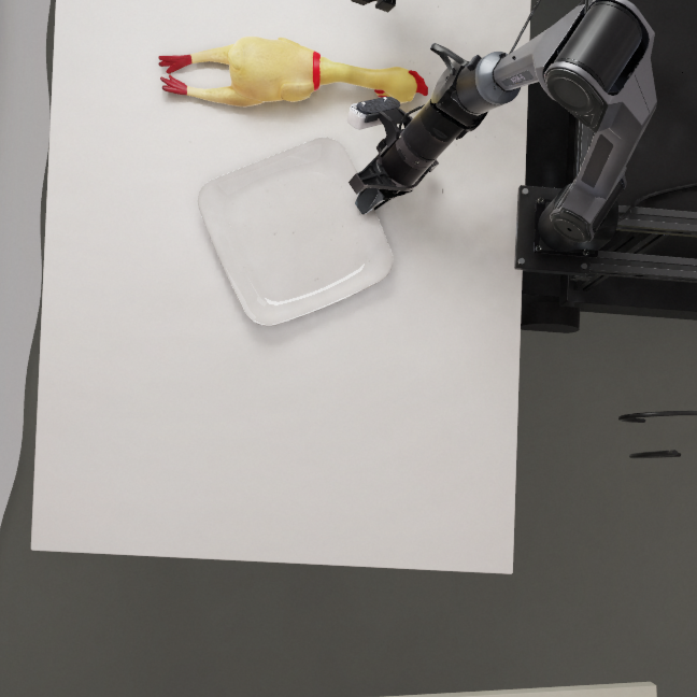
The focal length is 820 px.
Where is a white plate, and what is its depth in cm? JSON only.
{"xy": [296, 199], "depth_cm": 119.0}
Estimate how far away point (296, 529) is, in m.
1.165
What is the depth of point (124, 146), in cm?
117.9
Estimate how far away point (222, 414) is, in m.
1.166
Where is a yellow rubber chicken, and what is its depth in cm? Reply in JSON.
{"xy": [306, 70], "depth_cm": 115.2}
